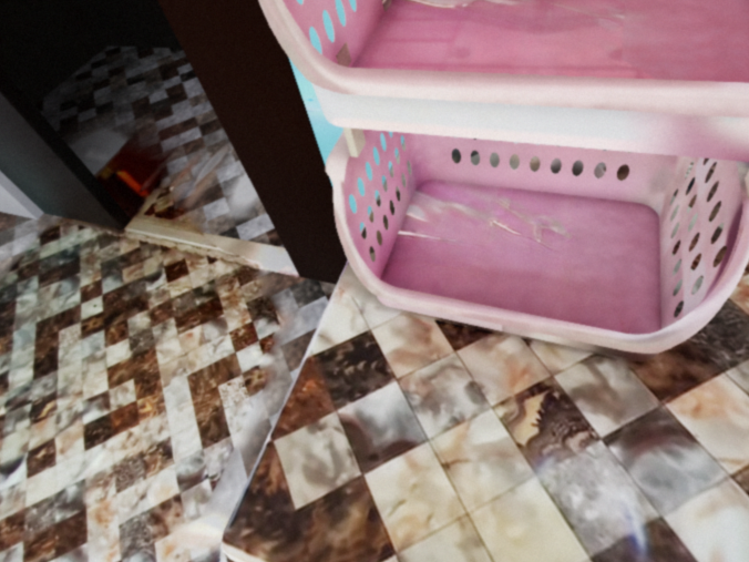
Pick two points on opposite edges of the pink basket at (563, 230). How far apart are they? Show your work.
Physical size: about 32.9 cm
Edge pixels: (338, 234), (748, 260)
Apparent size = sqrt((748 - 338)^2 + (260 - 234)^2) = 411 px
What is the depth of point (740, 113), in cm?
22.6
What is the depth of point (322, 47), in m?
0.346
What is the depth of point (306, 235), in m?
1.129
